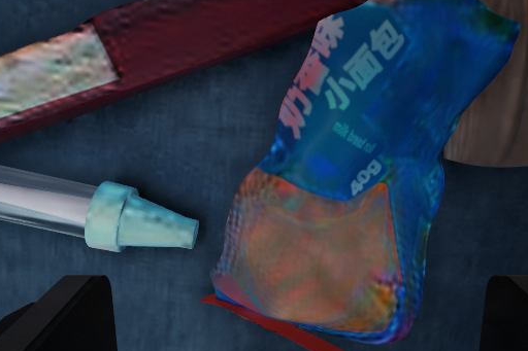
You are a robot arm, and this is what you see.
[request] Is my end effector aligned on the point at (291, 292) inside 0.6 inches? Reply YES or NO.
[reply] NO.
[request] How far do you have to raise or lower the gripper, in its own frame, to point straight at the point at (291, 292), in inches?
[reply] For the arm to point straight at the point at (291, 292), its up/down shift in the tool frame is 1.3 inches down.
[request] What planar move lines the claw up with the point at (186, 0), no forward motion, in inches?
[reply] Move the gripper 1.7 inches to the left and 2.9 inches up.
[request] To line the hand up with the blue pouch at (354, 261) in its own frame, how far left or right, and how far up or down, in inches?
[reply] To line the gripper up with the blue pouch at (354, 261) in its own frame, it should move 0.9 inches to the right and 0.8 inches down.
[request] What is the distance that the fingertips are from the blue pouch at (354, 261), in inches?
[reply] The gap is 3.1 inches.
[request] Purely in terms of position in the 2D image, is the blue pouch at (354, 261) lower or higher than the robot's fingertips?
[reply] The blue pouch at (354, 261) is higher in the 2D image.
